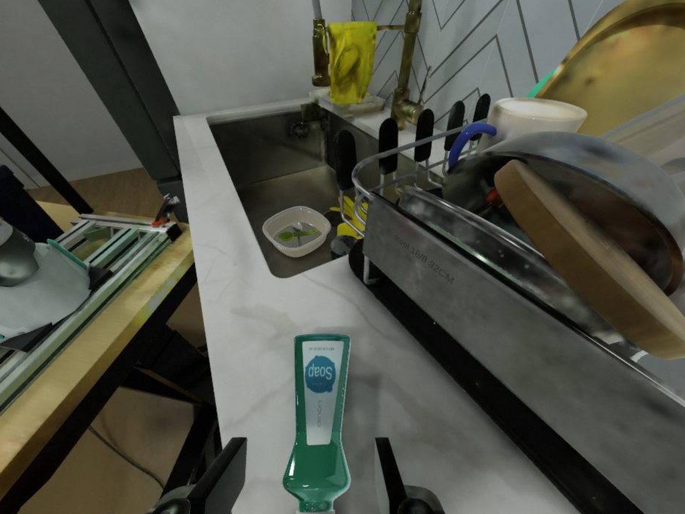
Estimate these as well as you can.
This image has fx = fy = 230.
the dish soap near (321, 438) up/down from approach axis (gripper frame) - 15 millimeters down
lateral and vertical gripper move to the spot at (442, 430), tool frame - 97 millimeters right / 25 millimeters down
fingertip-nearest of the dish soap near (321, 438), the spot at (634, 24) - The dish soap near (321, 438)
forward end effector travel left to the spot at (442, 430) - 69 millimeters
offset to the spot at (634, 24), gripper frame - 282 millimeters right / 323 millimeters up / 45 millimeters forward
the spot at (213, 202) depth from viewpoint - 402 millimeters
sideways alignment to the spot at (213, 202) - 204 millimeters left
